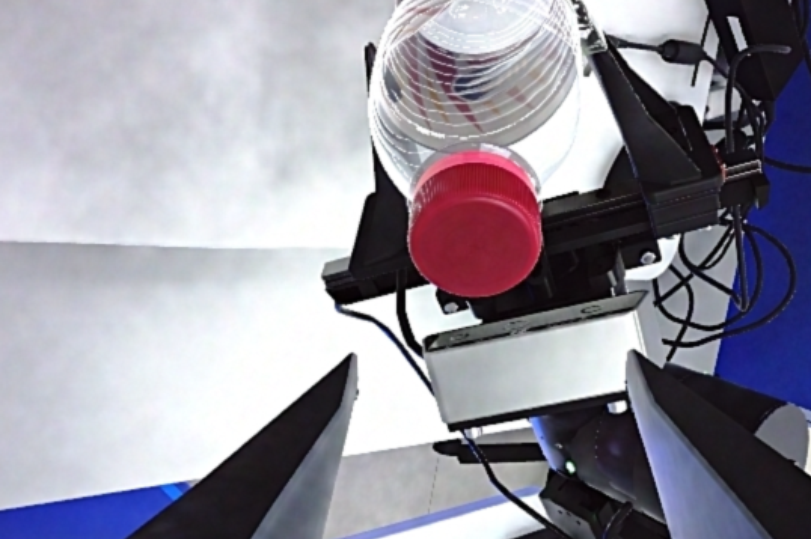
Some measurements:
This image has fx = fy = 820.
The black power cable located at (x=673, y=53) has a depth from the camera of 55cm.
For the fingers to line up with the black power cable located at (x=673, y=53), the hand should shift 13cm to the right.
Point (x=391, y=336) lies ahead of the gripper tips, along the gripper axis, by 20cm.
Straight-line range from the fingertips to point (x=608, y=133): 42cm.
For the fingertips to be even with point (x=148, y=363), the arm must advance 20cm.
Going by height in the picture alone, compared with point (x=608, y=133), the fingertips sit lower.
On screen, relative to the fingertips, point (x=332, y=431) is lower.
